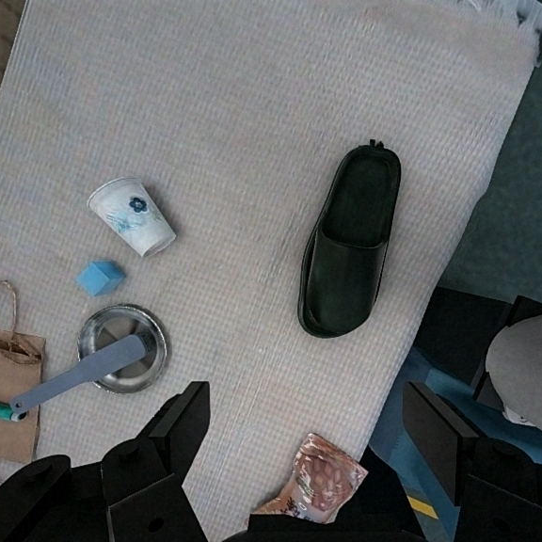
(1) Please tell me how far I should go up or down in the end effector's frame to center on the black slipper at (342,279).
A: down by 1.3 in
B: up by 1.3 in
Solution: B: up by 1.3 in
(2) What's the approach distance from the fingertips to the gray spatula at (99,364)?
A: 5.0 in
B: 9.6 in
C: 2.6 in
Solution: B: 9.6 in
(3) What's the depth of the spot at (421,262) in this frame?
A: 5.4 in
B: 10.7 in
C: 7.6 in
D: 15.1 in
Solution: D: 15.1 in
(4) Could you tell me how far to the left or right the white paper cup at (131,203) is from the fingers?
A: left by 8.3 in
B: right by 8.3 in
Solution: A: left by 8.3 in
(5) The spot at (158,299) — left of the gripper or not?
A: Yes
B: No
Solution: A: Yes
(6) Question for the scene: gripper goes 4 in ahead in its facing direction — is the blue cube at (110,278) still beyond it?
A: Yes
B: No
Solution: A: Yes
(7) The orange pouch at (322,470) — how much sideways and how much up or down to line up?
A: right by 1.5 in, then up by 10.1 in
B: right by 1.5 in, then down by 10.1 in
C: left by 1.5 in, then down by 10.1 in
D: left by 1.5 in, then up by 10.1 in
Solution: B: right by 1.5 in, then down by 10.1 in
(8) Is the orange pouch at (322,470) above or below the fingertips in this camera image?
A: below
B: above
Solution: A: below
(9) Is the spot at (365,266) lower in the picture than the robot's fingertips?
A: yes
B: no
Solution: B: no
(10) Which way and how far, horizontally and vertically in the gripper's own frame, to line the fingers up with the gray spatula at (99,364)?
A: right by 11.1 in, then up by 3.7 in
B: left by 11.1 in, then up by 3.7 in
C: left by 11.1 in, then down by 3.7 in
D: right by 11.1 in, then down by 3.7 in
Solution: C: left by 11.1 in, then down by 3.7 in
